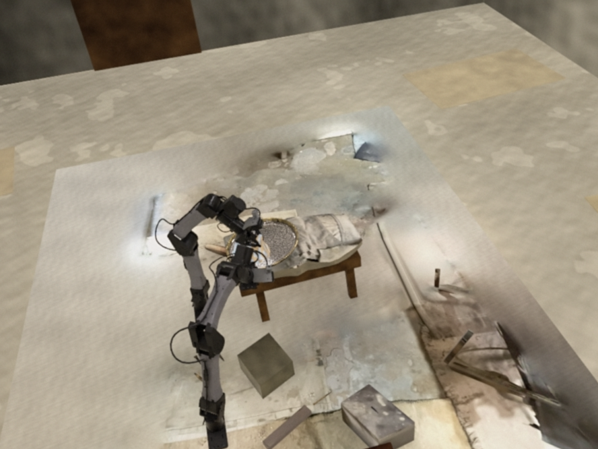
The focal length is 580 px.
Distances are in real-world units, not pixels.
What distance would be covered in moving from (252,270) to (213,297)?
256 millimetres

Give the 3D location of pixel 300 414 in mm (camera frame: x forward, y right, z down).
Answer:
(2133, 4, 695)

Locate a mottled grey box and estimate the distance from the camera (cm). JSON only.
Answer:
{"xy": [388, 421], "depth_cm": 197.2}

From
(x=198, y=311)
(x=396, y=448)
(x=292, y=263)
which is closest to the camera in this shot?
(x=396, y=448)

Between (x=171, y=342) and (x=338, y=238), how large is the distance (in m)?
0.884

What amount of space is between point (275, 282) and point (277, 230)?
9.89 inches

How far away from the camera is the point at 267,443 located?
2056 millimetres

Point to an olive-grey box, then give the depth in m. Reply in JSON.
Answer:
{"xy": [260, 360], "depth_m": 2.264}

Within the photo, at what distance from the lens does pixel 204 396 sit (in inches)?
80.86

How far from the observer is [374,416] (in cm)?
199.4

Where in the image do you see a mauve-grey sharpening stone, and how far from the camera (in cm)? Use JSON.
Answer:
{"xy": [269, 440], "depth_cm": 206.4}

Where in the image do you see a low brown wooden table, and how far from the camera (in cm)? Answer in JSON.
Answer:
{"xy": [262, 287], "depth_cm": 239.1}

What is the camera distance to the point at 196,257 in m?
2.426

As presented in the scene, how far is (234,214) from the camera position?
2.197 metres

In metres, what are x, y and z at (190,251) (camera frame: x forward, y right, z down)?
(2.359, -0.434, 0.110)

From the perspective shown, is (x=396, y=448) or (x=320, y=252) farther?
(x=320, y=252)

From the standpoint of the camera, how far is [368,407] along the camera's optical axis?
2.024m

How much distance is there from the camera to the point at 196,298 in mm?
2536

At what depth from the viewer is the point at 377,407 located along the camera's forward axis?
201.9 centimetres

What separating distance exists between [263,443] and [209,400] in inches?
9.69

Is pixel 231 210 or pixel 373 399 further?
pixel 231 210
